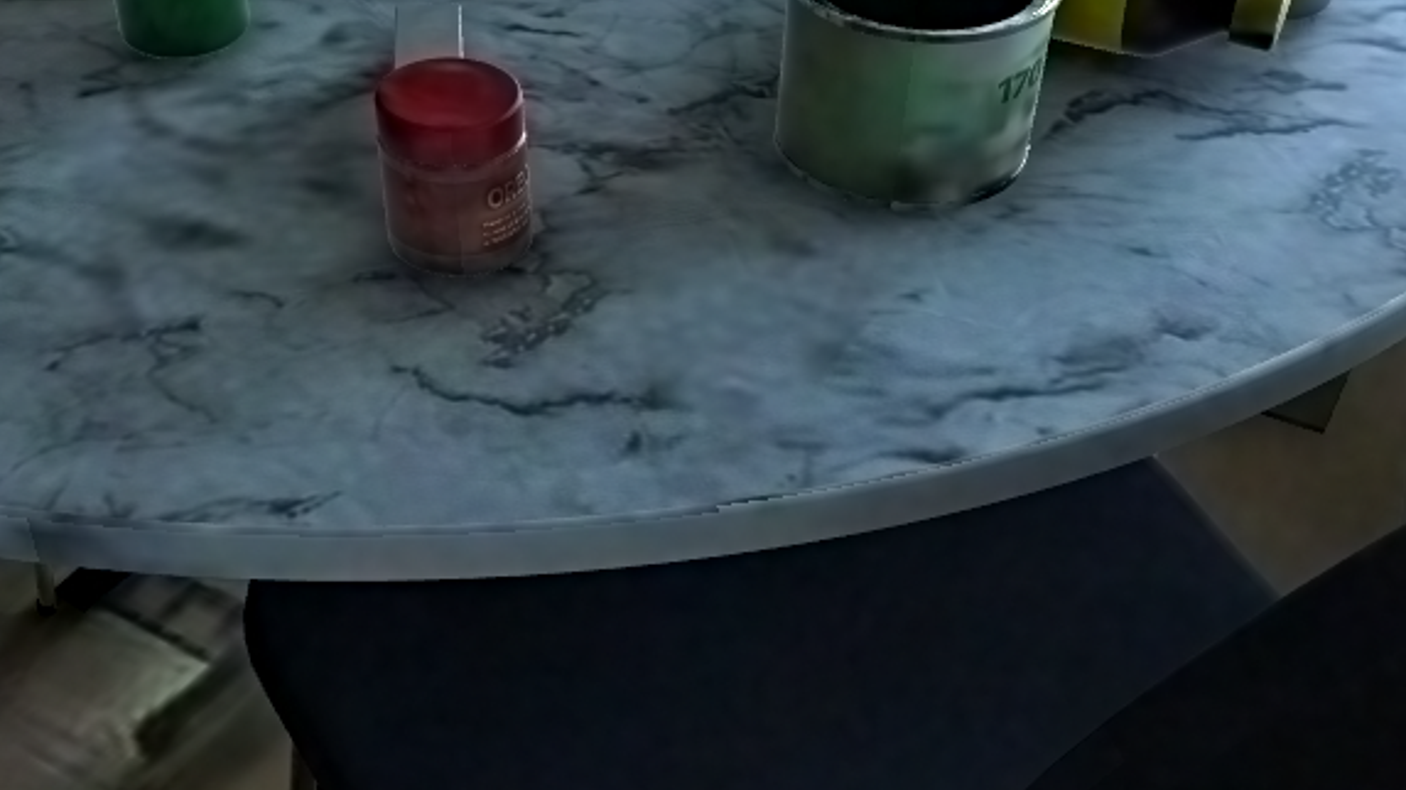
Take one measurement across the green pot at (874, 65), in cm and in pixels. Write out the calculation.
Physical size ≈ 7.9 cm
Edges: (783, 46), (1040, 79)
Apparent size = √((1040 − 783)² + (79 − 46)²) = 259 px
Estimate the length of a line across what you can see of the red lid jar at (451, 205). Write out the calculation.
Physical size ≈ 4.4 cm
Edges: (385, 208), (532, 203)
Apparent size = √((532 − 385)² + (208 − 203)²) = 147 px
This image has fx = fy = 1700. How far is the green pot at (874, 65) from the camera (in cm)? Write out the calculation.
Distance = focal length × physical size ÷ apparent size = 1700 × 7.9 ÷ 259 = 51.9 cm
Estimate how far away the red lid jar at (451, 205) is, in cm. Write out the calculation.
Distance = focal length × physical size ÷ apparent size = 1700 × 4.4 ÷ 147 = 50.9 cm
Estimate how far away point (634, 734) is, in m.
0.76
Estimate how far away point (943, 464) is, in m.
0.45
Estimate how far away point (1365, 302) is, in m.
0.50
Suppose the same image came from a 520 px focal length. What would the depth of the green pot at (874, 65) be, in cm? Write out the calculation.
Distance = focal length × physical size ÷ apparent size = 520 × 7.9 ÷ 259 = 15.9 cm
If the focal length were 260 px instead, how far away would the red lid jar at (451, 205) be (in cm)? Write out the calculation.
Distance = focal length × physical size ÷ apparent size = 260 × 4.4 ÷ 147 = 7.8 cm
